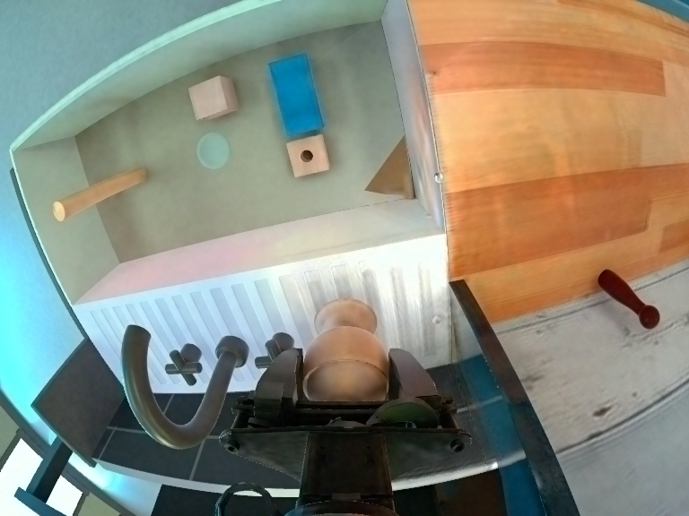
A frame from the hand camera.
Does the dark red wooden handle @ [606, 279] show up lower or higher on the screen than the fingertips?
higher

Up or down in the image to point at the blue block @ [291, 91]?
up

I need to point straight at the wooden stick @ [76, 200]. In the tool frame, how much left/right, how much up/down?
left by 196 millimeters; up by 102 millimeters

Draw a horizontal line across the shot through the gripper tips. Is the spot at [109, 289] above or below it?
above

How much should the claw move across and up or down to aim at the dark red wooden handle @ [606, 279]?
right by 215 millimeters; up by 38 millimeters

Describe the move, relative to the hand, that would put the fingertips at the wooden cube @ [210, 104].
left by 106 millimeters; up by 170 millimeters; forward by 76 millimeters

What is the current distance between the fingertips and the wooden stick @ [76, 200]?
approximately 222 millimeters

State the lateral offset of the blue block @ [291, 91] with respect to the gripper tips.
left by 41 millimeters

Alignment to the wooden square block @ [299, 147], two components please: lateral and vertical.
left by 37 millimeters; up by 134 millimeters

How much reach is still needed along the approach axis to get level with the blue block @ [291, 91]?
approximately 76 millimeters

